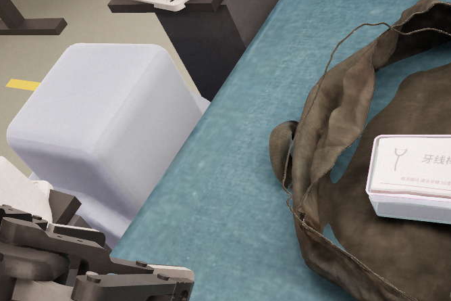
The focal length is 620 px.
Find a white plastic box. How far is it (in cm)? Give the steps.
Position in the image: (420, 162)
Edge pixels: (417, 220), (426, 134)
Span in pixels = sqrt((426 - 417)^2 + (220 - 134)^2) = 86 px
True span: about 7.0 cm
Distance from the camera = focal length * true span / span in pixels = 620 * 7.0 / 86 = 50.5 cm
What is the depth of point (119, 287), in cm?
21.9
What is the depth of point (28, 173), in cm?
221.8
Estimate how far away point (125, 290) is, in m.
0.223
